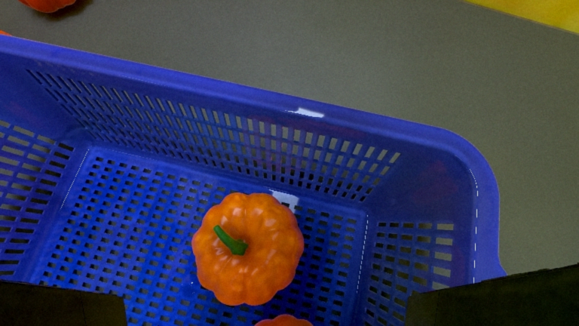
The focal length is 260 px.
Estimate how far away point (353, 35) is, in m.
0.28
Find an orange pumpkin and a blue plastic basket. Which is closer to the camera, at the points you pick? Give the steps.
Orange pumpkin: at (251, 228), depth: about 18.4 cm
Blue plastic basket: at (462, 197), depth: about 14.1 cm
Depths: 14.1 < 18.4
Answer: blue plastic basket
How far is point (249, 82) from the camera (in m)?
0.27
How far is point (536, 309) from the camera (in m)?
0.04
